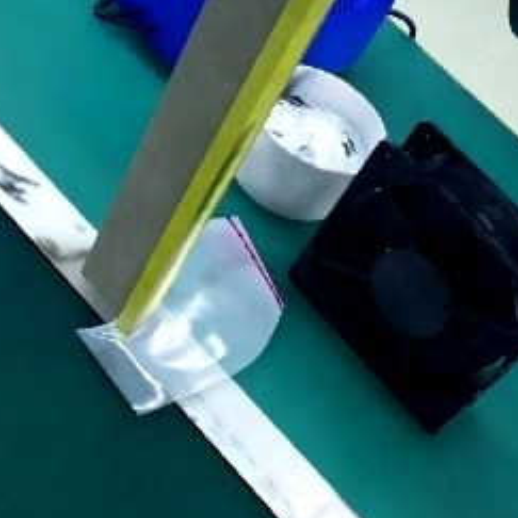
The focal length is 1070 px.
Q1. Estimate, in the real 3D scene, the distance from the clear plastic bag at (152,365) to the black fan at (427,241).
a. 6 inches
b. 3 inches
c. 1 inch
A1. a

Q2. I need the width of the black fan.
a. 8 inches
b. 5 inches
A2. b

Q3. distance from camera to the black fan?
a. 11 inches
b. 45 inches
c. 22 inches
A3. c

